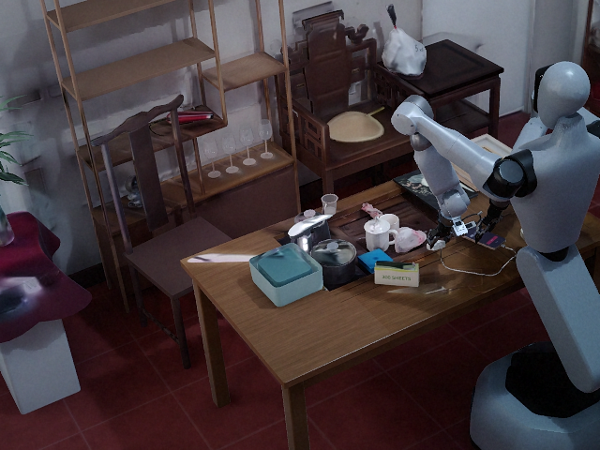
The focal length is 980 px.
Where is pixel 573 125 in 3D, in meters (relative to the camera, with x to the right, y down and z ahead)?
(0.816, -0.298, 2.913)

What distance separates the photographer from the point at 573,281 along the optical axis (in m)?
3.209

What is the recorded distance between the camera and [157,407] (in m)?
3.979

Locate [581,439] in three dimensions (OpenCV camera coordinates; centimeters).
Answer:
(96.0, 73.0, 332.5)

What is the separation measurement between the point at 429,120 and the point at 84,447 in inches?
75.49

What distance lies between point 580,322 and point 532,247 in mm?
288

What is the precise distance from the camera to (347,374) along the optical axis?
405.6cm

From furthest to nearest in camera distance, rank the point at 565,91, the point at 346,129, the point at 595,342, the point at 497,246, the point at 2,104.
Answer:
the point at 346,129, the point at 2,104, the point at 497,246, the point at 595,342, the point at 565,91

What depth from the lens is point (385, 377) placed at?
402.5cm

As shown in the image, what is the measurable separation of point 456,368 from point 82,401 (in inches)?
61.04

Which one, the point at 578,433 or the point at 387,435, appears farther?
the point at 387,435

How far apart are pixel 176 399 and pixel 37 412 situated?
1.888 feet

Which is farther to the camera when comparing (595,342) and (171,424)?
(171,424)

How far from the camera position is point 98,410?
3.991 meters

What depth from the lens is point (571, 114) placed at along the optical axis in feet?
9.604

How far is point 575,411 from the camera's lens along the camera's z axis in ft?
11.107

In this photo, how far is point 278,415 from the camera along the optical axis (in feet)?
12.759
